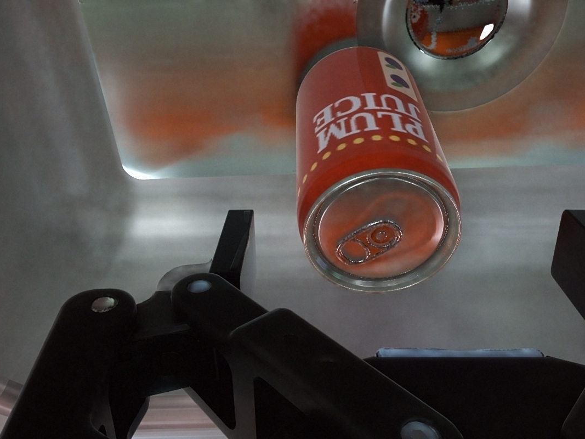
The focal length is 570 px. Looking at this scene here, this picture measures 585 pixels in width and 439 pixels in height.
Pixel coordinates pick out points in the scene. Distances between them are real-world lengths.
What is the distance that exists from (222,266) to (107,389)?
0.131 feet

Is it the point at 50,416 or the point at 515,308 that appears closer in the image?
the point at 50,416

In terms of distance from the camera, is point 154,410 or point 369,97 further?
point 154,410

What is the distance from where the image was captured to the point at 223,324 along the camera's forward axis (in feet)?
0.342

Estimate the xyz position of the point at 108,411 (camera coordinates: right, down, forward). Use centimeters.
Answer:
(-3.1, 3.3, 9.7)

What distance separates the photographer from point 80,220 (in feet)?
0.983

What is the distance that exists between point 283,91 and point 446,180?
0.370ft

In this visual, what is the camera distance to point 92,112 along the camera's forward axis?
0.904 feet

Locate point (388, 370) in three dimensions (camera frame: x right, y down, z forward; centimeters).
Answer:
(1.6, 2.6, 9.6)

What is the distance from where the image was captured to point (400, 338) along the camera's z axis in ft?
0.863

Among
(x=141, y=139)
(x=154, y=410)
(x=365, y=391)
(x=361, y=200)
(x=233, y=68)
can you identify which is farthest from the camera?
(x=141, y=139)

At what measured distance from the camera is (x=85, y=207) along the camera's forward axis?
0.300 metres

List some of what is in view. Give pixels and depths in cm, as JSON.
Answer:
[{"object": "red can", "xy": [362, 110], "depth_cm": 20.2}]

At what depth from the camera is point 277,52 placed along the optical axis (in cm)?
25.9

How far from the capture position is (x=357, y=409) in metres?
0.079

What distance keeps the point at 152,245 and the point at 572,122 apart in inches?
8.85

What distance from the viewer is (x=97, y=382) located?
0.303ft

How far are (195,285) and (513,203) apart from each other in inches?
9.12
